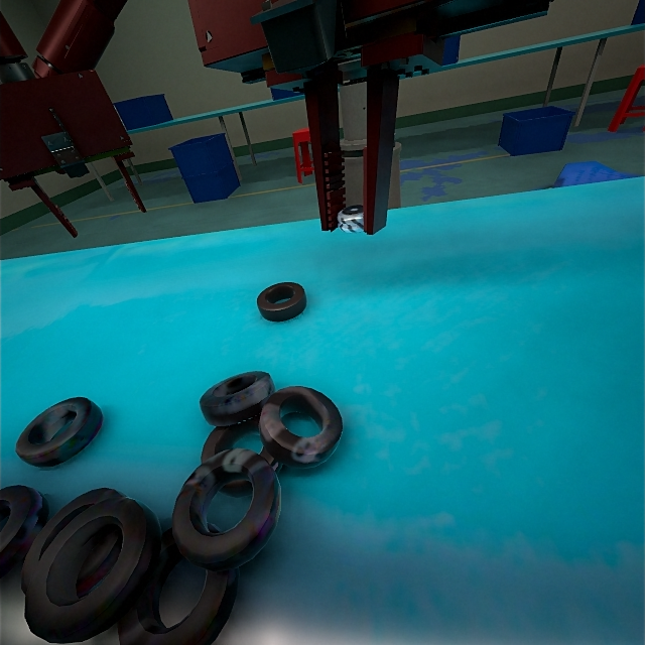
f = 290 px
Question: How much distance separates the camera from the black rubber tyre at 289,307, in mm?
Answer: 200 mm

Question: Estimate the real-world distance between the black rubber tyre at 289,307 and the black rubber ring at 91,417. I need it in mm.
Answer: 124 mm

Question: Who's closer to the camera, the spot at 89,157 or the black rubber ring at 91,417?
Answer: The black rubber ring at 91,417

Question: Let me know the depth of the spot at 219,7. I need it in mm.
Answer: 143 mm

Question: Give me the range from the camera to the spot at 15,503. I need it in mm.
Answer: 122 mm

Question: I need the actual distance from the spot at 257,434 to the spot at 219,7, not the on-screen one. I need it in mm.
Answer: 208 mm

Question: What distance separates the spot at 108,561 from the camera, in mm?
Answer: 103 mm

